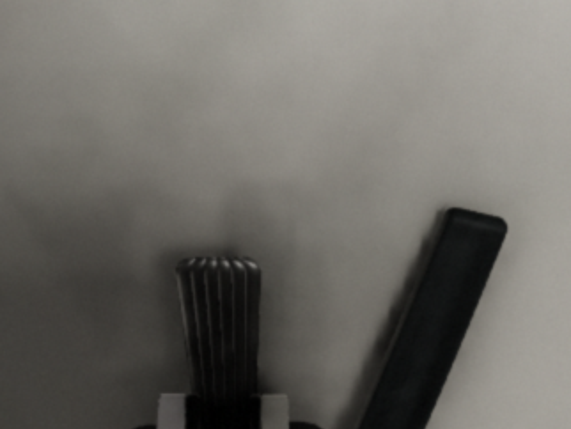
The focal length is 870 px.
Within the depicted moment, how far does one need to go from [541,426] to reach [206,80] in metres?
0.095

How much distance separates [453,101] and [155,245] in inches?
2.11

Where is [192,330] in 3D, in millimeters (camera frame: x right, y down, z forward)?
(-16, 20, 145)

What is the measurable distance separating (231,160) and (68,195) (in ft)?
0.090

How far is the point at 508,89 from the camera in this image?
13.7 cm

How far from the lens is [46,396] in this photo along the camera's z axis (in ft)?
0.527

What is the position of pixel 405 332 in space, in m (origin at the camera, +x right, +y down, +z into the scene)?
(0.021, 0.020, 0.150)

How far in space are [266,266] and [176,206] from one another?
0.063ft

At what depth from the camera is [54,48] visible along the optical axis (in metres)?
0.130

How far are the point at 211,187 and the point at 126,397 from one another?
48 mm

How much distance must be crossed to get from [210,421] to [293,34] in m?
0.068

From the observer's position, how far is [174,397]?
0.482ft

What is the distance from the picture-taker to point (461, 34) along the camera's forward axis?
0.132 meters

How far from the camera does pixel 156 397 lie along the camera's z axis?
16.2 cm

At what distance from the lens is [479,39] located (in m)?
0.133

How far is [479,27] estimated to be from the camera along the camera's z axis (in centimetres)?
13.2

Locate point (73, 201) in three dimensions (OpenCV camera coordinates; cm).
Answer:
(-3.5, -0.2, 14.2)

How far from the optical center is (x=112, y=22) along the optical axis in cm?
12.8
